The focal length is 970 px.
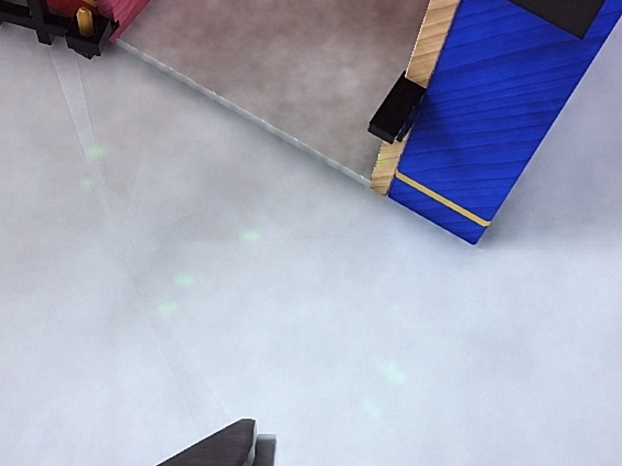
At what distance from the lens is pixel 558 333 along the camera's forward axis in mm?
273

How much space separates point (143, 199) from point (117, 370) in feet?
0.165

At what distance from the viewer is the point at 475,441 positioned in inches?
10.16

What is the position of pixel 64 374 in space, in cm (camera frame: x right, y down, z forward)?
(-6.4, 3.7, 25.5)

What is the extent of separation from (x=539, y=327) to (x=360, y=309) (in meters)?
0.052

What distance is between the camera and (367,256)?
277 mm

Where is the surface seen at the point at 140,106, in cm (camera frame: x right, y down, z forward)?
(-5.1, -3.8, 29.0)

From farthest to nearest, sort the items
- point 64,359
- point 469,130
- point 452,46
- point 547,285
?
1. point 547,285
2. point 64,359
3. point 469,130
4. point 452,46

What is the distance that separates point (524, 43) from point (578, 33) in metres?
0.014

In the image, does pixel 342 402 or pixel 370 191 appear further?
pixel 370 191

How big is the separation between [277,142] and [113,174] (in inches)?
1.92

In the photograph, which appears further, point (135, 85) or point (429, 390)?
point (135, 85)

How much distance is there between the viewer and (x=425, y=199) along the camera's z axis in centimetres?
27.4

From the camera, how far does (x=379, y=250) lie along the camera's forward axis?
0.278 meters

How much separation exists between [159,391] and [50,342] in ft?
0.105

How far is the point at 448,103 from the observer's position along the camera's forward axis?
231 millimetres

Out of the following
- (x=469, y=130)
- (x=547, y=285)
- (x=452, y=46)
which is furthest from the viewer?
(x=547, y=285)

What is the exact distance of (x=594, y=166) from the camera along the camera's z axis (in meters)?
0.297

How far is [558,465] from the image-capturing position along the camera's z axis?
0.258 metres

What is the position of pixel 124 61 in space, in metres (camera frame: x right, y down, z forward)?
(-0.057, -0.052, 0.296)

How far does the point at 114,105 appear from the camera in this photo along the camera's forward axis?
0.289 metres

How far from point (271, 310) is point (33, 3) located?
108mm

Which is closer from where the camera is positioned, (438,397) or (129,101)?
(438,397)
